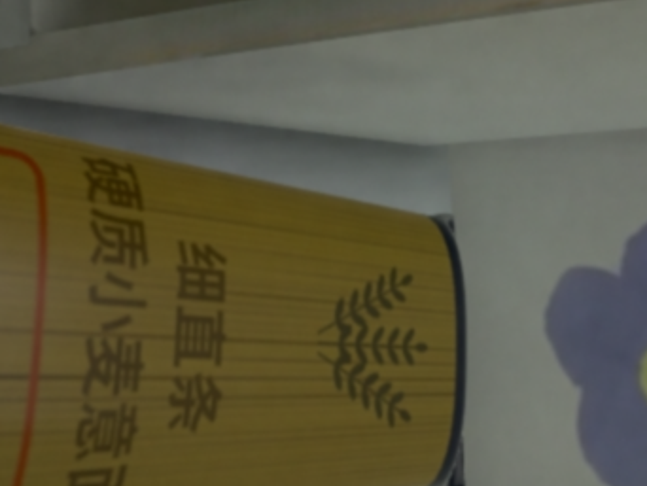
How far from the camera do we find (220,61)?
262 mm

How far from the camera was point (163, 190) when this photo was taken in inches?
8.26

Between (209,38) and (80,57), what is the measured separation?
3.6cm

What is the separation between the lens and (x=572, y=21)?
0.231 meters

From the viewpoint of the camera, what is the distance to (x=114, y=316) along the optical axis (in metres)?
0.196

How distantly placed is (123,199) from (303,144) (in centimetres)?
22.2

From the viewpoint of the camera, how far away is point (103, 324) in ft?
0.635

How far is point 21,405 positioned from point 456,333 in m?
0.120

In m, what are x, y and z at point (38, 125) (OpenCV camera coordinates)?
(-0.075, -0.031, 0.306)

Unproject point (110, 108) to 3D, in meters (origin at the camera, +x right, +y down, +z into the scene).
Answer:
(-0.061, -0.039, 0.330)

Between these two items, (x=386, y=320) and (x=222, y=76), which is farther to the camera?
(x=222, y=76)

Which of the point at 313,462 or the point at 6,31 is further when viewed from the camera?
the point at 6,31

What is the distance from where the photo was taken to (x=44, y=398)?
18.5 cm

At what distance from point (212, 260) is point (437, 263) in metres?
0.074

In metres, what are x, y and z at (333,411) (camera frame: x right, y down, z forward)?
(0.002, 0.034, 0.238)

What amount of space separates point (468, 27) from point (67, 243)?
94 mm

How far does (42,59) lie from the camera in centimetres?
27.8

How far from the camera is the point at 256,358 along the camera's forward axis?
22.1cm

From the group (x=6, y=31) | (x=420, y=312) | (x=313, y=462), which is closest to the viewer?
(x=313, y=462)

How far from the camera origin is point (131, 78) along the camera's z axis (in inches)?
11.04

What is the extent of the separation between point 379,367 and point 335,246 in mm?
29

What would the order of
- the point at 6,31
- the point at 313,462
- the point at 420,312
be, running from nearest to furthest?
the point at 313,462 → the point at 420,312 → the point at 6,31
